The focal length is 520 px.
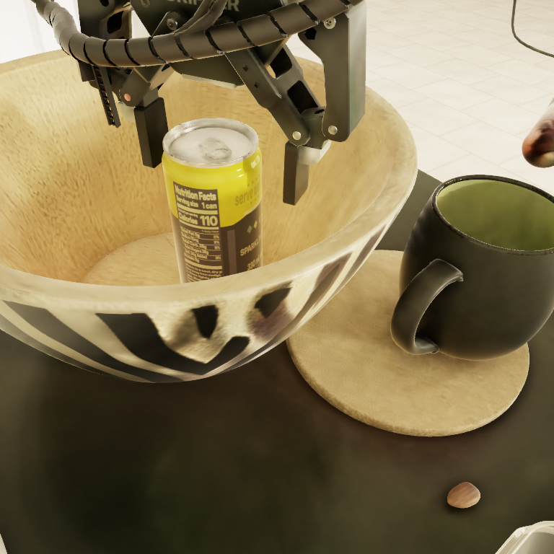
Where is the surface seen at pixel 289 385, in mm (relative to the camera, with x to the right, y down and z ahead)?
(9, 76, 365)

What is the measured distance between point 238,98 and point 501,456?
330 mm

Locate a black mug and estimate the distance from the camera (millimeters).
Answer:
[506, 259], 298 millimeters

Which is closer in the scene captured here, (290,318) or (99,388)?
(290,318)

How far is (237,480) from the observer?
312 millimetres

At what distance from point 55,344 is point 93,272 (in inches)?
7.52

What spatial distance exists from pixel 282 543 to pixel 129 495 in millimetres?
92

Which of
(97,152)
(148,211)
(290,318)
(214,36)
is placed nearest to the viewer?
(214,36)

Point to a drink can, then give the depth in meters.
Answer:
(195, 182), 0.281 meters

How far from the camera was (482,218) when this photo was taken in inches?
15.26

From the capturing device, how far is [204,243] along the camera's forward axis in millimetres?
310

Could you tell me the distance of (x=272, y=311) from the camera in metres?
0.239

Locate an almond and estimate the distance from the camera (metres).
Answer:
(456,496), 0.302 metres

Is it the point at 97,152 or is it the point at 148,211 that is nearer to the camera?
the point at 97,152

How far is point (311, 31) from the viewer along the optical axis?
0.226 m

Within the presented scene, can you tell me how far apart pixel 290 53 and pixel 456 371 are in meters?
0.240

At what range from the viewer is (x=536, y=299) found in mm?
313

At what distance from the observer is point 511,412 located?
356 mm

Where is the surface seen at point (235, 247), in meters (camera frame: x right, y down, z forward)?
(-0.025, -0.018, 0.315)

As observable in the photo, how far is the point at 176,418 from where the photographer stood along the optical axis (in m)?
0.342
